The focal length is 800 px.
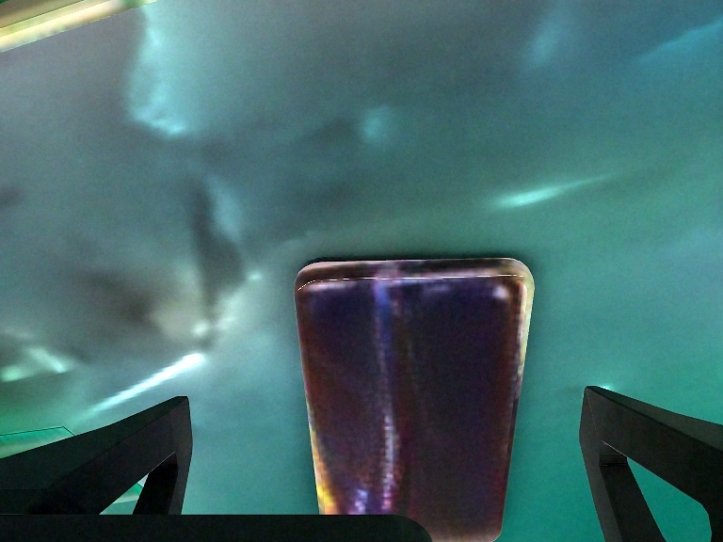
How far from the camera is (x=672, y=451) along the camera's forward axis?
13.2cm

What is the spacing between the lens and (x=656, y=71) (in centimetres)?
19.6

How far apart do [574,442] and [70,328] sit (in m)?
0.178

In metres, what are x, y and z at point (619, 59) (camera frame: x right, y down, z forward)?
(0.063, -0.051, 0.194)

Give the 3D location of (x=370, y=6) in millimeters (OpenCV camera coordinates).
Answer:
(2, -62, 185)

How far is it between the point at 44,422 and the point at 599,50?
0.218 meters

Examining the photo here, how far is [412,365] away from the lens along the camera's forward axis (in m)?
0.250

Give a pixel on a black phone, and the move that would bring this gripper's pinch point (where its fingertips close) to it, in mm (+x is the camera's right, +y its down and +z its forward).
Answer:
[421, 336], offset (13, -13, 60)

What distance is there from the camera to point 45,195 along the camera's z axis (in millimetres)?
220

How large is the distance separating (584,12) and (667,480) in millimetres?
109

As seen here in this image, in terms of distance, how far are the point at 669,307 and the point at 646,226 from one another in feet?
0.111

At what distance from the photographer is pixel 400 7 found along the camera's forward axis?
0.609 feet

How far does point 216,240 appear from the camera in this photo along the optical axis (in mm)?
229

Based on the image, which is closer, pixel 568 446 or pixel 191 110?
pixel 191 110

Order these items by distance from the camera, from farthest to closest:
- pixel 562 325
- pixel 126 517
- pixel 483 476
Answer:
pixel 483 476 > pixel 562 325 > pixel 126 517

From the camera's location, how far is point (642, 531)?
15.6 centimetres

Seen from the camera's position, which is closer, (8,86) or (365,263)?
(8,86)

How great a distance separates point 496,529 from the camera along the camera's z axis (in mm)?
307
